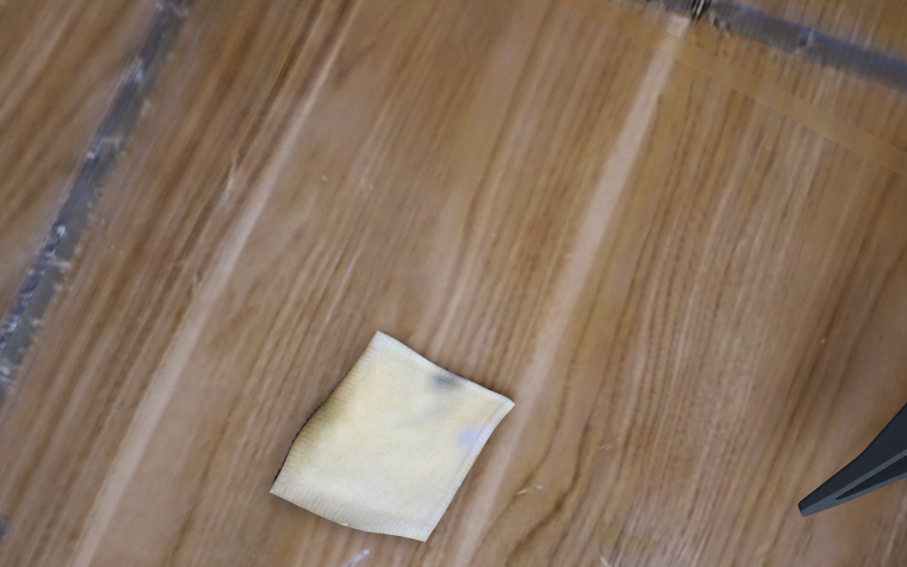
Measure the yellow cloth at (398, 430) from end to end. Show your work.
Actual span ≈ 9.8 cm
Opposite edges: (339, 523), (440, 367)
Span in pixels = √((440 − 339)² + (523 − 367)²) = 186 px
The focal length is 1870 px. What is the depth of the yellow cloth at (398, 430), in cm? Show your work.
Depth = focal length × actual span ÷ span in pixels = 1870 × 9.8 ÷ 186 = 98.5 cm
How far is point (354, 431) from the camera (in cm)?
94.1
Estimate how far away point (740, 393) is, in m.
0.970
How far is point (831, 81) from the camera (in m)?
1.037
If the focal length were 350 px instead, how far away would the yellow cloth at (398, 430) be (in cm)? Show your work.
Depth = focal length × actual span ÷ span in pixels = 350 × 9.8 ÷ 186 = 18.4 cm
